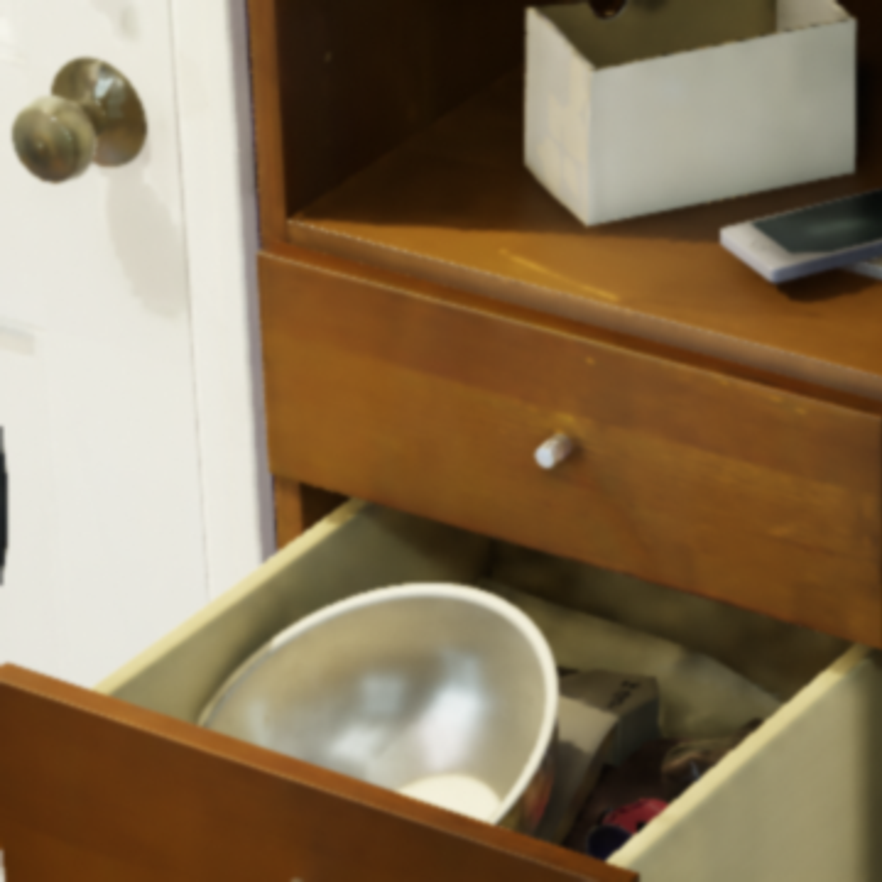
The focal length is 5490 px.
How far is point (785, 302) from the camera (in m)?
2.580
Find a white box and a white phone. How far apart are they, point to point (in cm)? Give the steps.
White box: pixel (709, 79), depth ≈ 264.3 cm
White phone: pixel (790, 246), depth ≈ 259.6 cm
Offset in the image plane ≈ 9.1 cm
Depth offset = 264.3 - 259.6 = 4.7 cm
Total distance = sqrt(offset in the image plane^2 + depth offset^2) = sqrt(9.1^2 + 4.7^2) = 10.2 cm
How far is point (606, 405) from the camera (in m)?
2.584
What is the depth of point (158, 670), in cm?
260.8
